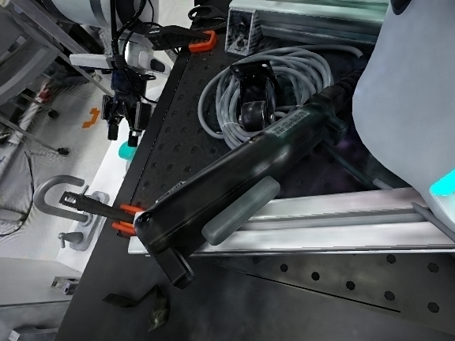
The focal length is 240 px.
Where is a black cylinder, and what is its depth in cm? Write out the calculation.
Pixel: (215, 195)
Endpoints: (152, 259), (339, 119)
Apparent size = √((339 - 152)² + (259 - 119)²) = 234 px
True size ≈ 16.9 cm
Depth = focal length × true size / apparent size = 240 × 16.9 / 234 = 17.3 cm
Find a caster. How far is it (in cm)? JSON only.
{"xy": [258, 75], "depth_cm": 23.6}
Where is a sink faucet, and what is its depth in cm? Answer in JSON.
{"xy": [49, 181], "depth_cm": 53.5}
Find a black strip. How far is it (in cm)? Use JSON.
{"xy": [114, 298], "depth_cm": 24.3}
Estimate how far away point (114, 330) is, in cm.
24.6
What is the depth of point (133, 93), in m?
0.543
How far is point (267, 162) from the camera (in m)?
0.174
